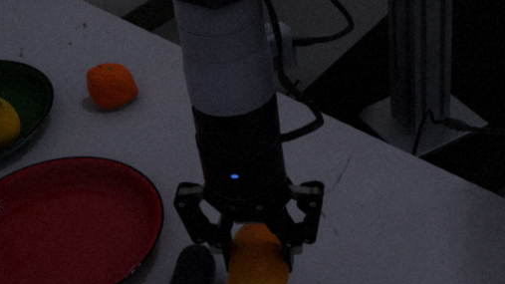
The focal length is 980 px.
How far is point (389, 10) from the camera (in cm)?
169.1
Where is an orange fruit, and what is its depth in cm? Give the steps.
Position in the image: (109, 89)
Edge pixels: (101, 63), (120, 106)
Size in the image = √((120 − 101)² + (106 − 63)²) = 47 px
Physical size ≈ 6.1 cm
Depth = focal length × physical size ÷ size in the image = 980 × 6.1 ÷ 47 = 127.2 cm
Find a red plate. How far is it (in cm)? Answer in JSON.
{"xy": [105, 228], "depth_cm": 110.8}
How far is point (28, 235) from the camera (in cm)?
111.3
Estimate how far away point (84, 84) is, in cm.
133.6
